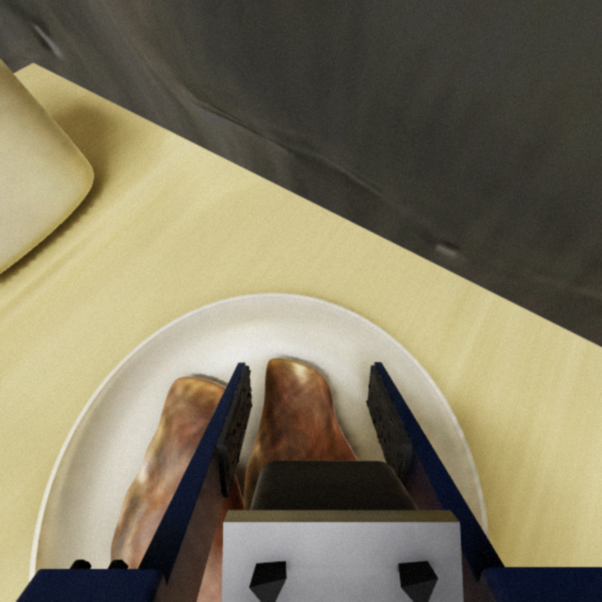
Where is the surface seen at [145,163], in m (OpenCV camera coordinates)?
(-0.155, -0.137, 0.272)

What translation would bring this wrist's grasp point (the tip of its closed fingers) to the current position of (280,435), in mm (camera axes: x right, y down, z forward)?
(-16, 30, 6)

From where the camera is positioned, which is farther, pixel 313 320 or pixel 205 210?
pixel 205 210

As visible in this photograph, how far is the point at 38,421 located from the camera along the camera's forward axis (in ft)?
0.58

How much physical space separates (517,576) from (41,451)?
0.24 m

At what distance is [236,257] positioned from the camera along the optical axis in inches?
8.95

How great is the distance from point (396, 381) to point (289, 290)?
10.1cm

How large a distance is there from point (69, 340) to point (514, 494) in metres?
0.31

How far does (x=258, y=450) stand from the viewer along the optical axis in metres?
0.15

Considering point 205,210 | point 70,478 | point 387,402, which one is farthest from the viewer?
point 205,210

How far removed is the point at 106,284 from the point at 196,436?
5.77 inches

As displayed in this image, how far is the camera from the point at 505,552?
0.15 metres

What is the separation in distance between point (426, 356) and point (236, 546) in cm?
18.9

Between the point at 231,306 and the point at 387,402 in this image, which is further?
the point at 231,306

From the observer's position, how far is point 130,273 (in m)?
0.22

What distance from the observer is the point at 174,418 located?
0.16 meters

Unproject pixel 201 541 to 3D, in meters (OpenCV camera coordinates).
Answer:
(-0.029, 0.069, 0.079)

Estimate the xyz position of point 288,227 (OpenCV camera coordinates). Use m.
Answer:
(-0.011, -0.065, 0.239)

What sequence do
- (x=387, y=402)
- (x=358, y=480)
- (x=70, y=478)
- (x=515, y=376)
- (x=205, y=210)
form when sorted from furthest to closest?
(x=205, y=210), (x=515, y=376), (x=70, y=478), (x=387, y=402), (x=358, y=480)

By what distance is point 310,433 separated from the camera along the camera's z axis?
152 mm

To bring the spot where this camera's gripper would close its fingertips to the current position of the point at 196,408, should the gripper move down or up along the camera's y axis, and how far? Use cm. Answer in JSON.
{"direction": "down", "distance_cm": 1.8}

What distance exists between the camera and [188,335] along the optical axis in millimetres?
178

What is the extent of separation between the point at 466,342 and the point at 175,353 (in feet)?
0.66

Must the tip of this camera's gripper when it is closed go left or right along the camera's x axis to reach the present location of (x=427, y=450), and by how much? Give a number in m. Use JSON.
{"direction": "right", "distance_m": 0.037}

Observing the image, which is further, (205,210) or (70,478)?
(205,210)

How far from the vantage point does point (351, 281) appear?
217 mm

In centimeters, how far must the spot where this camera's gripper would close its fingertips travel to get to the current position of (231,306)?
7.2
